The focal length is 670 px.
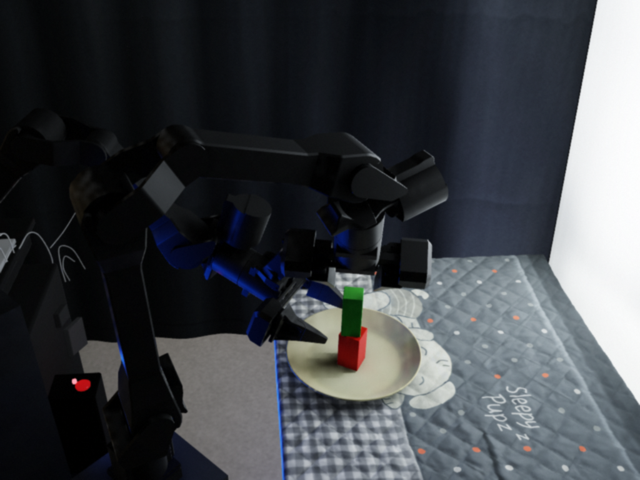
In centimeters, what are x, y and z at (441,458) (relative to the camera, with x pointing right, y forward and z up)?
(15.4, 85.2, -27.7)

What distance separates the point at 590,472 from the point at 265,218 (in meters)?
0.533

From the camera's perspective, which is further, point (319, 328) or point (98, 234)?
point (319, 328)

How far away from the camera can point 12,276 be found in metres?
1.430

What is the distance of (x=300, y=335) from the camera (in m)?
0.938

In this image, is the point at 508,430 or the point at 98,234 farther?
the point at 508,430

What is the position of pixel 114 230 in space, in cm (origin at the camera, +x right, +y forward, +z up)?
(-17.9, 58.6, 0.8)

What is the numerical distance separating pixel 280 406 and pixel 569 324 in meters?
0.485

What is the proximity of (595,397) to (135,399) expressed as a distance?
0.630m

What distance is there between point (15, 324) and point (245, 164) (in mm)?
674

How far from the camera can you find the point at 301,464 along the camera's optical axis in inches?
33.19

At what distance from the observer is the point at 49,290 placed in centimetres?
144.0

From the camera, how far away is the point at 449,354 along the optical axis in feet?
3.331

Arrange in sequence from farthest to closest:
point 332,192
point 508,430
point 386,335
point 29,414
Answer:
1. point 29,414
2. point 386,335
3. point 508,430
4. point 332,192

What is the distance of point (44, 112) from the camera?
35.89 inches

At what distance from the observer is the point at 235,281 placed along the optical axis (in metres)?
0.981

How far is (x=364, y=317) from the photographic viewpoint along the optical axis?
105.9 centimetres
